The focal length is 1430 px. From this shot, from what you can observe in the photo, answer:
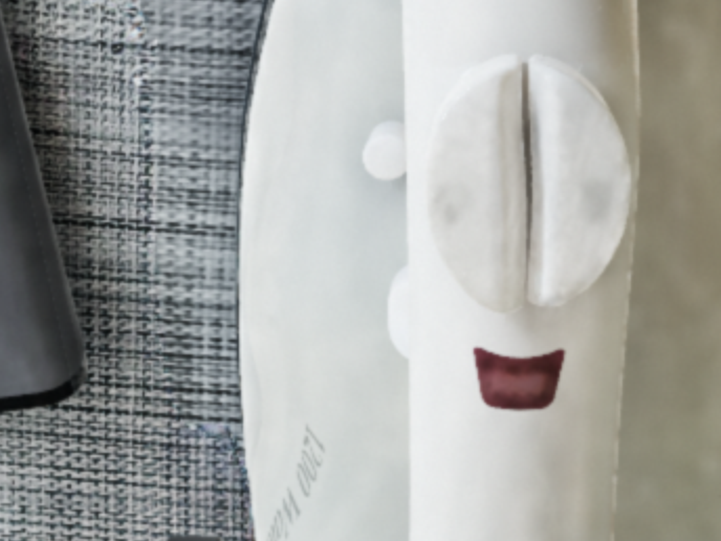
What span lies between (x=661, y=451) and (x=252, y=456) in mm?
86

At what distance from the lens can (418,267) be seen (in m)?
0.20

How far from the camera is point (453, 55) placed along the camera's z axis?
7.62 inches

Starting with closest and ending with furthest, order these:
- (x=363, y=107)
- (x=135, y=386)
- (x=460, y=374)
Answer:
(x=460, y=374) → (x=363, y=107) → (x=135, y=386)

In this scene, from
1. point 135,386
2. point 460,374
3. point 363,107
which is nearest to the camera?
point 460,374

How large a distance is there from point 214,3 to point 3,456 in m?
0.12

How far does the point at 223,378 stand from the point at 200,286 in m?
0.02

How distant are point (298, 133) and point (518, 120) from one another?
103 millimetres

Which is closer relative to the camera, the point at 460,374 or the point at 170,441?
the point at 460,374

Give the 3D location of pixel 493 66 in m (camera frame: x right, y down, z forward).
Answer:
(0.017, -0.027, 0.185)

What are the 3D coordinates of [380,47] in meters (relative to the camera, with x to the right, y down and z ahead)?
(0.004, -0.041, 0.265)

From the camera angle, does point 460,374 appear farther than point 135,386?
No

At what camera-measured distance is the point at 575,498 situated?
0.20 meters

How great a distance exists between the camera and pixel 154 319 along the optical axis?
0.33 meters

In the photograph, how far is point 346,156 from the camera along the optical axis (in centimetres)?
27.5

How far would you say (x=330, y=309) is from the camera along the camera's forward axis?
27.9 cm

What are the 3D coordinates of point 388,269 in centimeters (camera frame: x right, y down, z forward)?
(0.5, 0.0, 27.3)

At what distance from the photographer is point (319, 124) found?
277 mm

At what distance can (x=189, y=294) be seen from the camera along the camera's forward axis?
328 millimetres

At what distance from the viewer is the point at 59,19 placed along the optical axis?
0.31m

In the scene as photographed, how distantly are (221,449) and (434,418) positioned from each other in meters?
0.15

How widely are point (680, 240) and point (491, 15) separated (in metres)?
0.09
